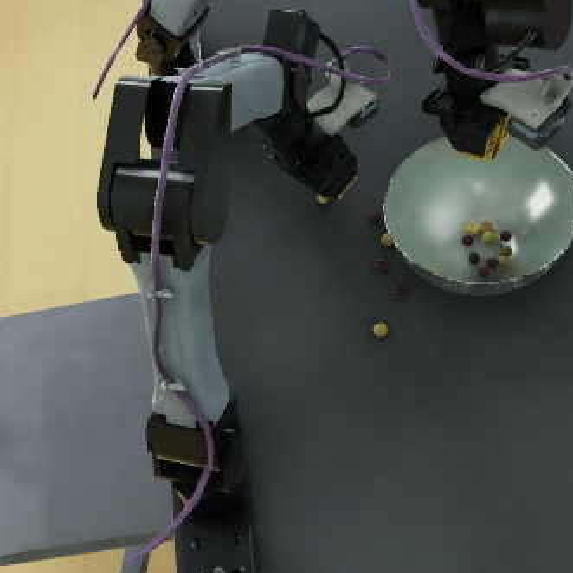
**distance from camera to the mixing bowl at (421, 220)?**
1173 millimeters

**distance from camera to the spot at (476, 187)?**
1185 millimeters

**distance from camera to the spot at (257, 35)?**
1426 millimeters

**distance from camera to the spot at (251, 274)?**
1196 millimeters

**distance from camera to the spot at (412, 357)?**
1103 millimeters

**distance from camera to the spot at (232, 312)?**
1170 millimeters

**If I'm looking through this camera, how far away is the spot at (466, 238)?**
1163 millimeters

**How far are the spot at (466, 238) and the spot at (251, 274) from each other?**
257 millimeters

